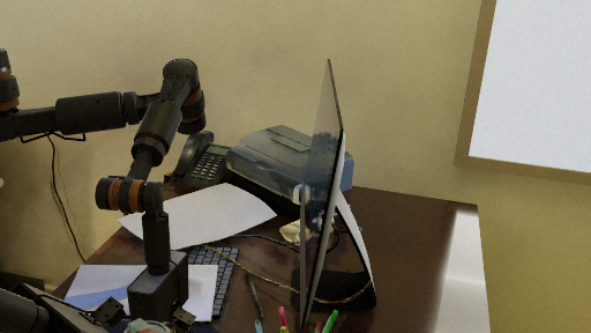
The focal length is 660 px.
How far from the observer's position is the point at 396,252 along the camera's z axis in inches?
63.14

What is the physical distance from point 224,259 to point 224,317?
0.211 metres

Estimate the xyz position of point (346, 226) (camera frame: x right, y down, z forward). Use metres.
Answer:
(0.100, 0.116, 1.284)

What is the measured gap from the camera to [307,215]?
136.2cm

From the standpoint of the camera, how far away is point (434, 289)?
1458mm

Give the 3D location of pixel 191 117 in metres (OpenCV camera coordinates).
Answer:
(-0.203, -0.095, 1.276)

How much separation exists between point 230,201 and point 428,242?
0.520 meters

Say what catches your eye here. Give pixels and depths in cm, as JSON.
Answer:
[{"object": "telephone handset", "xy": [191, 152], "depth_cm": 191.0}, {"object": "black desktop monitor", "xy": [324, 197], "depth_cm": 108.4}, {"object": "pen", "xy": [255, 297], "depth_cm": 135.7}]

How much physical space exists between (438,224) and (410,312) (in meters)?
0.449

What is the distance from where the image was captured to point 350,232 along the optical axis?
1.289 meters

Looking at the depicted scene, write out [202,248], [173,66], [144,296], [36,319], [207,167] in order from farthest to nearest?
[207,167] > [202,248] > [173,66] > [144,296] > [36,319]

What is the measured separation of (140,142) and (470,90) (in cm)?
115.6

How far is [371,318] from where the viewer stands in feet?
4.384

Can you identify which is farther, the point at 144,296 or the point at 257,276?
the point at 257,276

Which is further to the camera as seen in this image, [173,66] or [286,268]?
[286,268]

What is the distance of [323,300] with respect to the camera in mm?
1321

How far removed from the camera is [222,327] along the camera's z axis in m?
1.270

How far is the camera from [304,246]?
1.336 m
